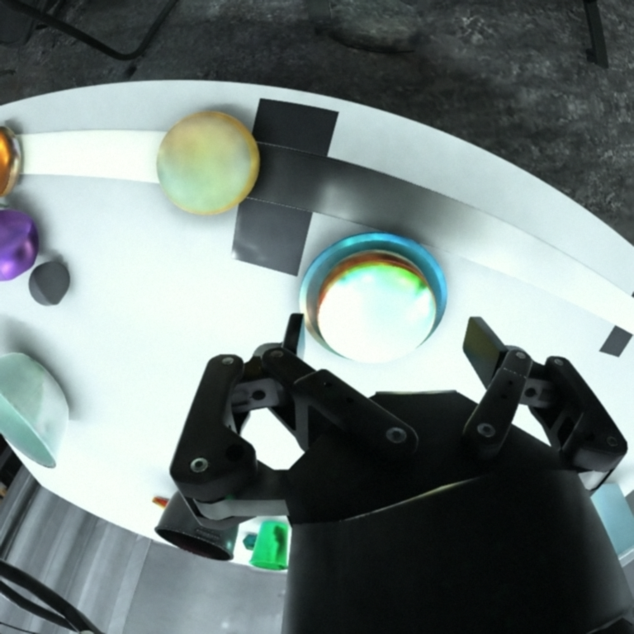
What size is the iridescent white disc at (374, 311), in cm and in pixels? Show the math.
True size ≈ 7.1 cm
Edge pixels: (317, 311), (435, 311)
Size in the image = 435 − 317 = 118 px
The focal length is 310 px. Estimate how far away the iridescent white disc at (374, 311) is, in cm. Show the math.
Depth = focal length × true size ÷ size in the image = 310 × 7.1 ÷ 118 = 18.7 cm
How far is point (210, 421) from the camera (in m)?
0.08
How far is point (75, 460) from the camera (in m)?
0.40
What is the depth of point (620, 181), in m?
0.74
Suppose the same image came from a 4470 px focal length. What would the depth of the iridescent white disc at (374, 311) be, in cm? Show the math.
Depth = focal length × true size ÷ size in the image = 4470 × 7.1 ÷ 118 = 269.0 cm
